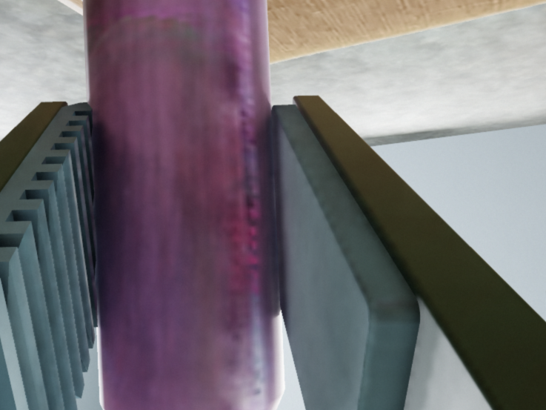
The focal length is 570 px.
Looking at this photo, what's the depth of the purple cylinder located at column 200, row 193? 63 millimetres.
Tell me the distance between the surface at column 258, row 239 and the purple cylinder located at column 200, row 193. 9 millimetres.
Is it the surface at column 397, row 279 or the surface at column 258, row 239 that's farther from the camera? The surface at column 258, row 239.
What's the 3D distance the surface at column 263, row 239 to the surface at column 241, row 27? 26 millimetres.
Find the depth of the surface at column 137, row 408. 61 millimetres.
